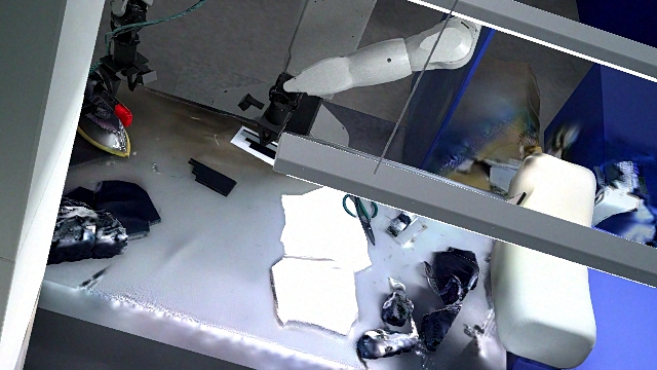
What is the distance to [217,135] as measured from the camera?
130.09 inches

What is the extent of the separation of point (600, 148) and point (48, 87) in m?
3.021

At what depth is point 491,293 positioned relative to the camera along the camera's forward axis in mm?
3207

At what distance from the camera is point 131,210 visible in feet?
9.849

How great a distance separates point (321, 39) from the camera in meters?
3.483

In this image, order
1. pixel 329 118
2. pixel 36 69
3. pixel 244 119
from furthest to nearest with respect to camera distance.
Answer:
pixel 329 118 > pixel 244 119 > pixel 36 69

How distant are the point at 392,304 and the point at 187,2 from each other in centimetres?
234.6

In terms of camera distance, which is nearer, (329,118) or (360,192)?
(360,192)

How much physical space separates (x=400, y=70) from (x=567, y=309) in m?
0.735

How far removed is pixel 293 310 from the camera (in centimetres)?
294.6

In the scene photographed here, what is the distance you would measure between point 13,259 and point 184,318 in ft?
2.762

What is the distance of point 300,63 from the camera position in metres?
3.550

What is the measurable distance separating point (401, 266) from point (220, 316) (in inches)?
21.52

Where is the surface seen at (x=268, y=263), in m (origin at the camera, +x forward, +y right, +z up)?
(3.040, -0.151, -0.197)

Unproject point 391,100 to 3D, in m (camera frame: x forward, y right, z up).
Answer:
(4.960, 0.258, 0.346)

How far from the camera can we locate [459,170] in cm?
464.2

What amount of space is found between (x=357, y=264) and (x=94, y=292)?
69.3 centimetres

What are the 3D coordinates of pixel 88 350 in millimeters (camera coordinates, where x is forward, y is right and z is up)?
(3093, -611, -423)

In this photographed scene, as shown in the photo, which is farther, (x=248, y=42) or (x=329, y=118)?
(x=248, y=42)

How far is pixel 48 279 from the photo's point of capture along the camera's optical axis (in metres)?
2.802

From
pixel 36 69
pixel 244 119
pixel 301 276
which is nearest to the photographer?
pixel 36 69

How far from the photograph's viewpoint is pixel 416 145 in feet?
15.055

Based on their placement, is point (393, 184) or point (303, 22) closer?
point (393, 184)
